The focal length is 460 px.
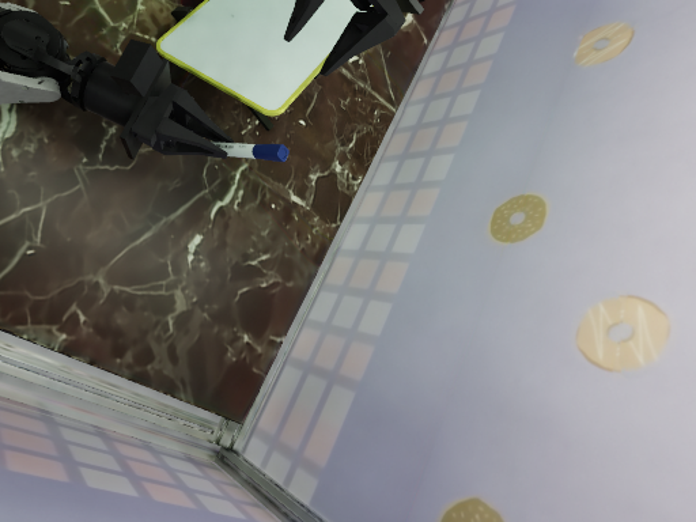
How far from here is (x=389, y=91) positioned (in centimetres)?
98.2

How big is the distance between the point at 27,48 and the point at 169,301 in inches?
14.59

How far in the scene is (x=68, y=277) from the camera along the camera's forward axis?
0.612m

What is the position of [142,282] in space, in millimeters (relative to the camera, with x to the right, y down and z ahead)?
(-304, 31, 673)

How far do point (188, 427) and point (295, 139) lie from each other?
0.530 m

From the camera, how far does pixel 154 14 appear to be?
0.665m

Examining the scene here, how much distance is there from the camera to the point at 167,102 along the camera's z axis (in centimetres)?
49.4

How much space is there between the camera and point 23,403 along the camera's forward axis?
0.619 m

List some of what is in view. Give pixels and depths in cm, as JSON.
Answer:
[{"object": "blue marker cap", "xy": [273, 151], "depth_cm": 49.0}]

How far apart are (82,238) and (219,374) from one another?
0.299 meters

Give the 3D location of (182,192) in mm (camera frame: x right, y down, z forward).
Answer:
(-255, -106, 705)

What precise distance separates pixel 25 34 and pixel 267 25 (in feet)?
1.078

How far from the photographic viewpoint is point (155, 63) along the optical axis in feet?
1.439

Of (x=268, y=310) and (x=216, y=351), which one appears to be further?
(x=268, y=310)

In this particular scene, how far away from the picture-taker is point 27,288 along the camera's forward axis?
584mm

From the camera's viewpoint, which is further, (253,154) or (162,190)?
(162,190)

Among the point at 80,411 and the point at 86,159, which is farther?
the point at 80,411

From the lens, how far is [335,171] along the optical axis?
89.7 centimetres
